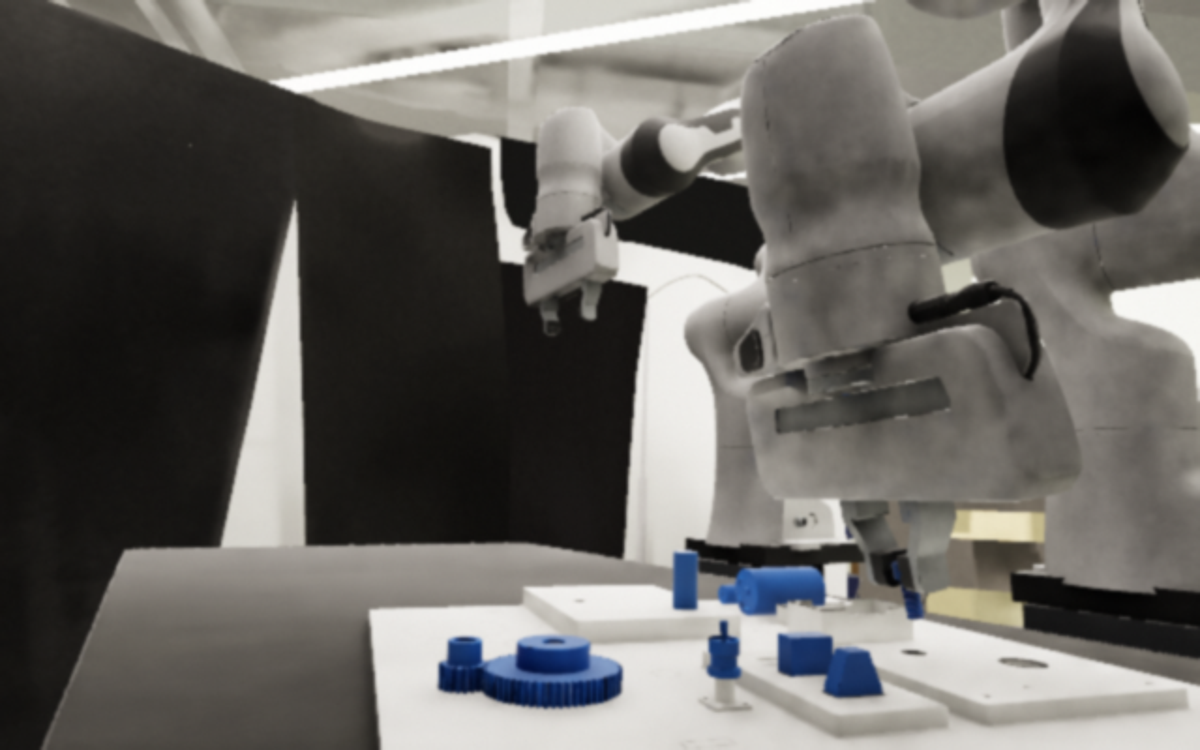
**Next, the distance between the small blue gear at pixel column 465, row 660 and the blue block at pixel column 848, row 677. No need to be exact.**
approx. 0.16 m

**ok so the blue block at pixel column 848, row 677 and the blue cylinder at pixel column 683, row 567, which one is further away from the camera in this shot**
the blue cylinder

**I need the width of the blue block at pixel column 848, row 677. No need to be exact.**
approx. 0.02 m

